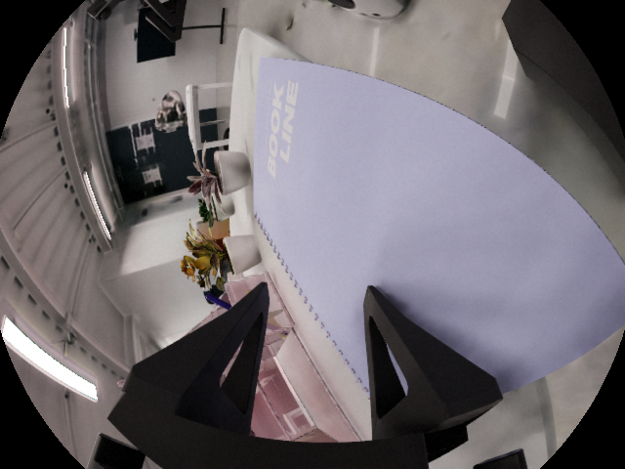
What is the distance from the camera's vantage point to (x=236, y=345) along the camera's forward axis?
0.066m

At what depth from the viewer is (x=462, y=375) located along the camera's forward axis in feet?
0.130

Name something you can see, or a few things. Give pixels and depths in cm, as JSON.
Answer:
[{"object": "pinkish leaf plant", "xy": [231, 162], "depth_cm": 25.4}, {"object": "orange flower plant", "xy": [246, 248], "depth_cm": 33.0}]

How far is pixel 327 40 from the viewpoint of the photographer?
0.985m

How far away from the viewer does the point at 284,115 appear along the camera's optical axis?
5.54 inches

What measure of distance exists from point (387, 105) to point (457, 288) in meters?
0.072

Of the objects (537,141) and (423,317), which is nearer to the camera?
(423,317)

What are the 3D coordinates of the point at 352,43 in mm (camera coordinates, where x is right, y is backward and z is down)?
(205, -860, -990)

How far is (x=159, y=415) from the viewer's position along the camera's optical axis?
2.8 centimetres

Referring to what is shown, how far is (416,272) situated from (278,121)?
0.137 meters

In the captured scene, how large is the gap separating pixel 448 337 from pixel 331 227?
0.278 feet

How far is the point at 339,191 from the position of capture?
113mm

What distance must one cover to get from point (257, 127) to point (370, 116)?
0.144 m

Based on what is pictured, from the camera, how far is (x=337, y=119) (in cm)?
9.8

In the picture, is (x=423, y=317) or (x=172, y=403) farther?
(x=423, y=317)

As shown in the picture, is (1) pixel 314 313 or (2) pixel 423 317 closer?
(2) pixel 423 317

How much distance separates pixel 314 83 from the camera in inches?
4.04

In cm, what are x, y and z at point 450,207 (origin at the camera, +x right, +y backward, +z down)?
(4.5, -6.3, -0.9)
